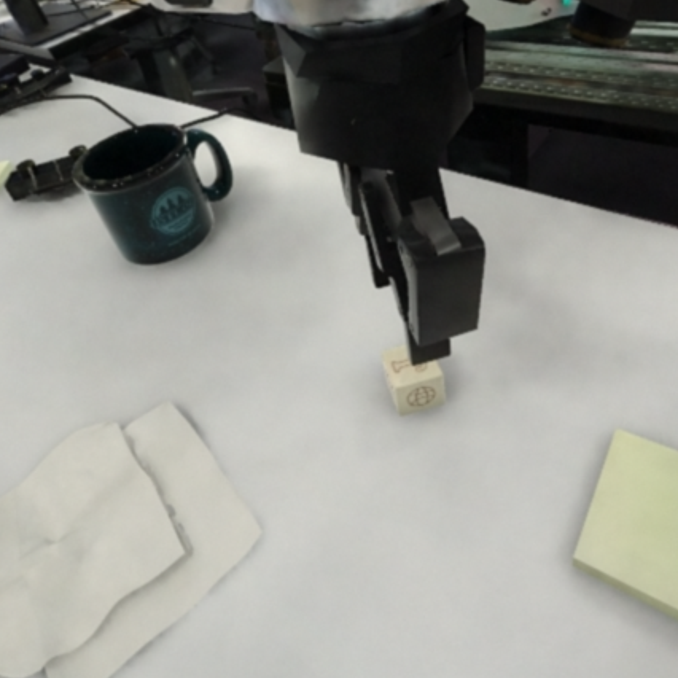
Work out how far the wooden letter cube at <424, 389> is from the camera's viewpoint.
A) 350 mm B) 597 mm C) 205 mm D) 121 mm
A

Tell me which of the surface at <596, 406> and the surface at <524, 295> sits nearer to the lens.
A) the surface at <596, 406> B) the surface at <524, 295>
A

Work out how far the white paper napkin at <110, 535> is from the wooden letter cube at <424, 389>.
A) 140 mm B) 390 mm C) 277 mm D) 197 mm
D

